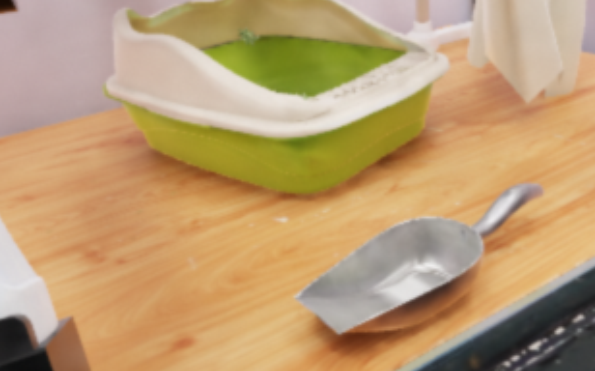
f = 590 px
camera-to-spot at pixel (219, 161) distance - 25.4 inches.
closer: the spot at pixel (418, 298) or the spot at pixel (76, 277) - The spot at pixel (418, 298).
measured distance the spot at pixel (541, 22) to the grey scoop at (406, 283) - 15.1 inches.
measured depth of the grey scoop at (406, 283) - 17.3 inches.
farthest of the spot at pixel (501, 238) and the spot at pixel (541, 22) - The spot at pixel (541, 22).
estimated depth of the spot at pixel (159, 279) - 19.8 inches.
